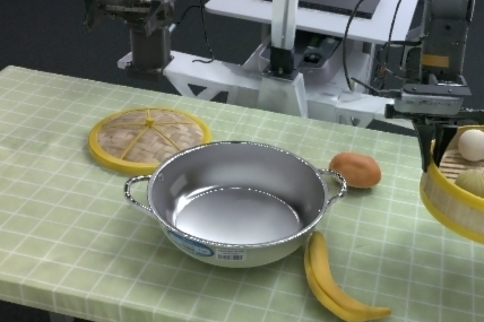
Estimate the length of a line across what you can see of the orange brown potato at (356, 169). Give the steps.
True size ≈ 9.3 cm
Edges: (329, 164), (380, 175)
Size in pixels = √((380 - 329)² + (175 - 164)²) = 52 px
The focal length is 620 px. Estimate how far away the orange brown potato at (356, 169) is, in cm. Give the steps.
Depth = focal length × true size / size in pixels = 620 × 9.3 / 52 = 110.9 cm
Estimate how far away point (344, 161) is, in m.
1.090
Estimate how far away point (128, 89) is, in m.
1.346
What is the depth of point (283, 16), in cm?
134.6
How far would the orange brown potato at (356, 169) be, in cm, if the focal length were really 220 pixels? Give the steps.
Depth = focal length × true size / size in pixels = 220 × 9.3 / 52 = 39.3 cm
